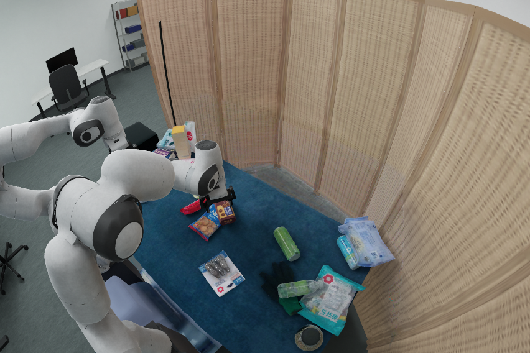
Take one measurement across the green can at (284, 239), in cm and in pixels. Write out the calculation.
Actual span ≈ 15.3 cm
Opposite edges: (277, 227), (296, 259)
Span in pixels = √((296 - 277)² + (259 - 227)²) = 37 px
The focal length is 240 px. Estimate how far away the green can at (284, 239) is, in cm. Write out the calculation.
Depth = focal length × actual span / span in pixels = 240 × 15.3 / 37 = 99.2 cm
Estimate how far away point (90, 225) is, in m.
0.29
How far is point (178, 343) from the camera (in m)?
0.70
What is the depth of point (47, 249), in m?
0.26
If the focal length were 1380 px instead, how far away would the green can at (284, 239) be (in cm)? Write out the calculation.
Depth = focal length × actual span / span in pixels = 1380 × 15.3 / 37 = 570.6 cm
